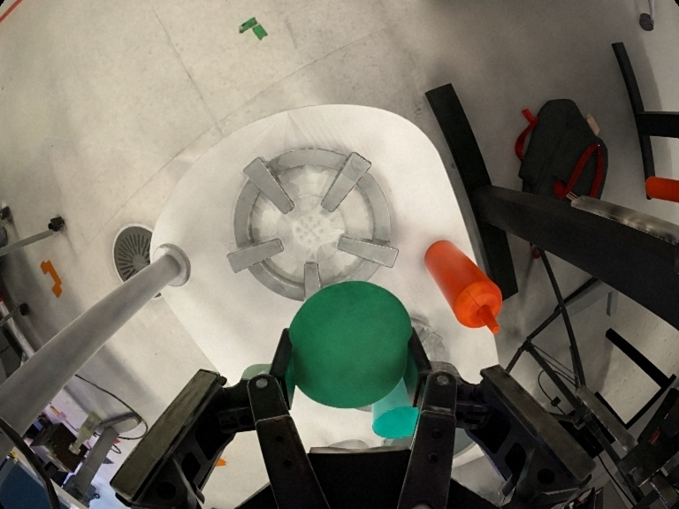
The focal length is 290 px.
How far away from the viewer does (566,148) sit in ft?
1.853

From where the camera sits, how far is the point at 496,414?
0.300ft

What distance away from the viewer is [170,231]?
241mm

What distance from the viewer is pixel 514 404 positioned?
76 millimetres

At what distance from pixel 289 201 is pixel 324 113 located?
0.077 meters

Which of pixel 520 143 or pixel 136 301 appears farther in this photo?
pixel 520 143

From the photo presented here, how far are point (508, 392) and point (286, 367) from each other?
8.6 cm

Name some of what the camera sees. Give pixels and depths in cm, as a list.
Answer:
- backpack [565, 169]: 57.6 cm
- orange squeeze bottle [446, 266]: 20.7 cm
- green ball [346, 332]: 11.6 cm

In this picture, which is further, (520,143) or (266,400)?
(520,143)

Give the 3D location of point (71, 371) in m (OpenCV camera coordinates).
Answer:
(-0.150, 0.066, 0.103)

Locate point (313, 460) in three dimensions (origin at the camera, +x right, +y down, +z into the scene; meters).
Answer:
(-0.008, 0.060, 0.069)

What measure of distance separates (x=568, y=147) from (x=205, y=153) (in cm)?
82.1

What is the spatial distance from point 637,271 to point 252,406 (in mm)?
399

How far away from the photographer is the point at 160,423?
0.221ft

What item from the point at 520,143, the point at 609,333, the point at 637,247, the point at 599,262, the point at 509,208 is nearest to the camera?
the point at 637,247

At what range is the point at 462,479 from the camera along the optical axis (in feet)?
1.173

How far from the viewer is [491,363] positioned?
30.1 cm

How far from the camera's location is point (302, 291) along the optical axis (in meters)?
0.250
